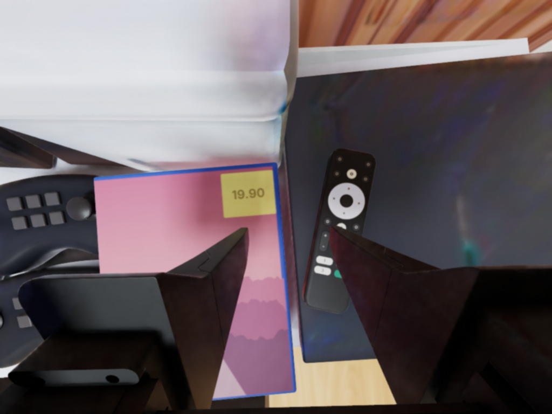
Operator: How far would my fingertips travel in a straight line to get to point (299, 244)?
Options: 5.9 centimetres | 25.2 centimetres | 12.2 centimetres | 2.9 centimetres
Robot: 5.9 centimetres
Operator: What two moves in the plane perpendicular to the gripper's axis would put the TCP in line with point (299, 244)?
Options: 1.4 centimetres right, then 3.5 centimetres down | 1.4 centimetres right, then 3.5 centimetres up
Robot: 1.4 centimetres right, then 3.5 centimetres down
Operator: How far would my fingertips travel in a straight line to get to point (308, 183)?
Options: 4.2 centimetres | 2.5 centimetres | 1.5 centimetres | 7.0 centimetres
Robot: 7.0 centimetres
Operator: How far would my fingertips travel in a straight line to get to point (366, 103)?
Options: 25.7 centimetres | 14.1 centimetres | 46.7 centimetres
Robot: 14.1 centimetres
